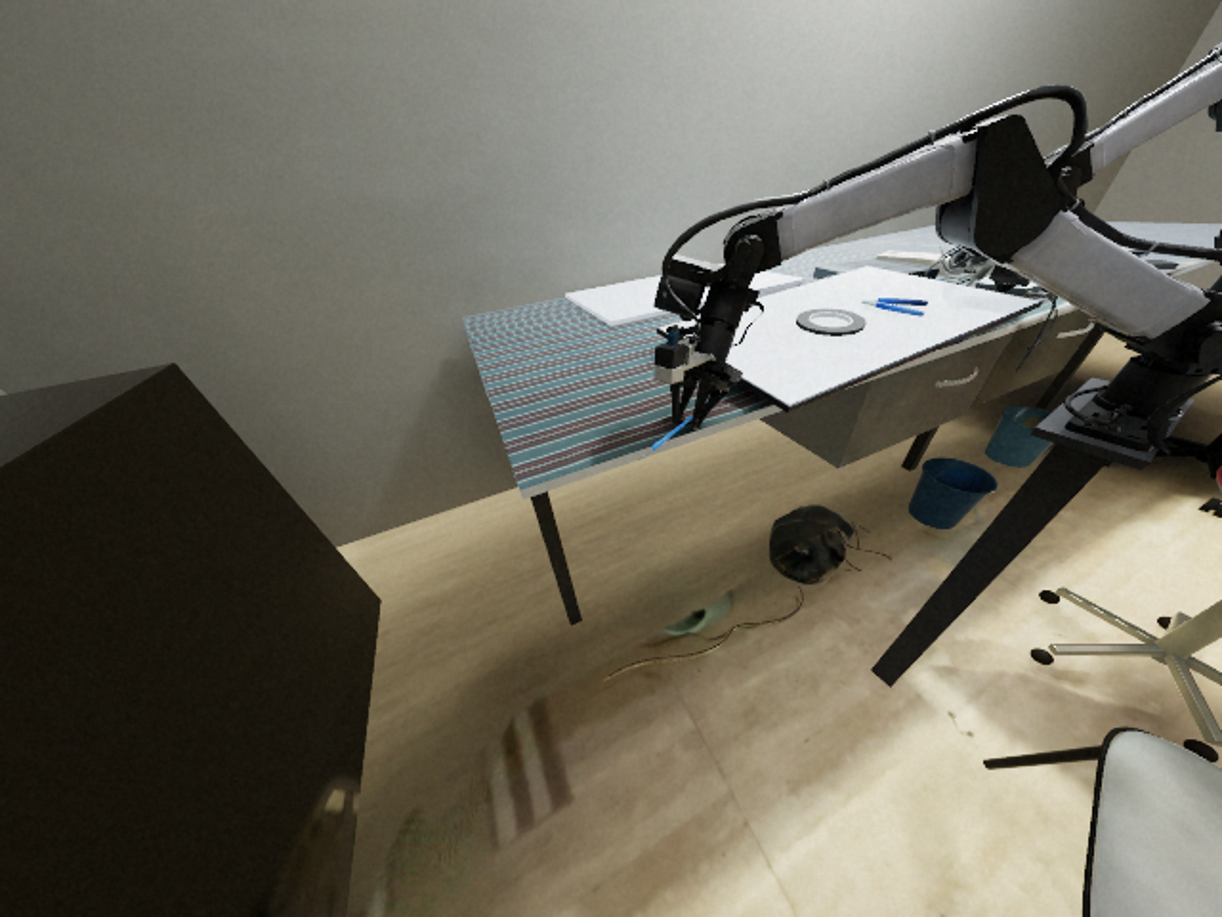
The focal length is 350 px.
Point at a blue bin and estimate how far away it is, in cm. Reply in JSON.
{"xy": [934, 503], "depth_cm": 127.8}
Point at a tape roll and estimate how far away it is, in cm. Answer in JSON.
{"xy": [804, 325], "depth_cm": 69.7}
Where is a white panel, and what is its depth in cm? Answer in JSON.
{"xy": [613, 302], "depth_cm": 115.3}
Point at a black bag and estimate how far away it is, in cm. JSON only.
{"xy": [806, 556], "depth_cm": 116.5}
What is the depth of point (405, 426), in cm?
137.4
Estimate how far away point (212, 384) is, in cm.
108.3
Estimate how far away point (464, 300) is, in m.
1.229
